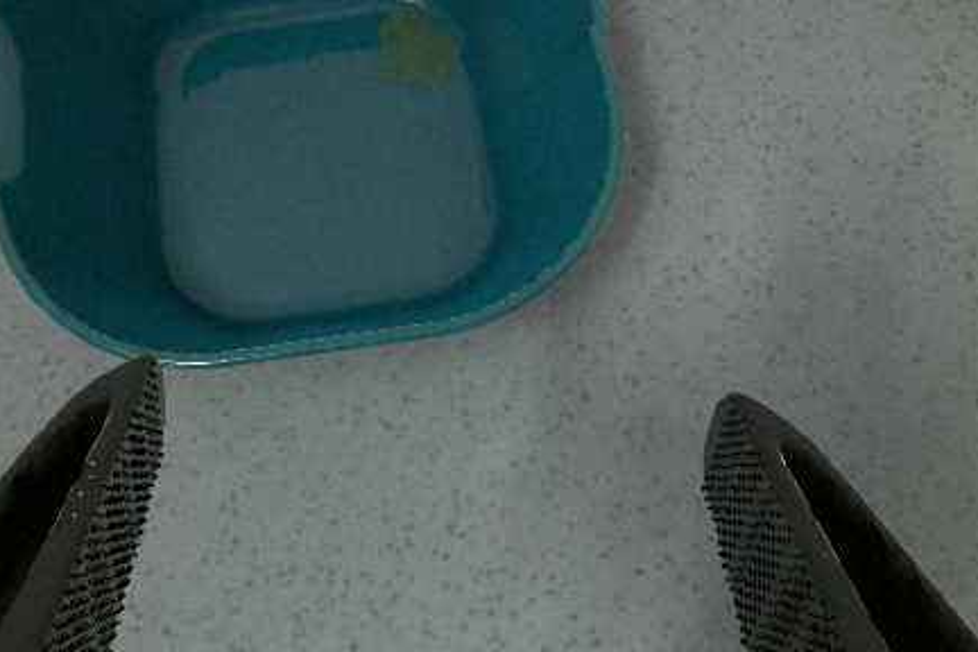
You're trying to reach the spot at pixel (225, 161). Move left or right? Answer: left
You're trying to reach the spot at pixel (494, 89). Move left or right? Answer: right
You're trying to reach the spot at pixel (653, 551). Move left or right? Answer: right
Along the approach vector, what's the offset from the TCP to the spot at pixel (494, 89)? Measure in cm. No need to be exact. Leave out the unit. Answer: 30
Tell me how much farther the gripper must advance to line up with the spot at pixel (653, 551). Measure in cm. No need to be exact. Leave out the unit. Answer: 16
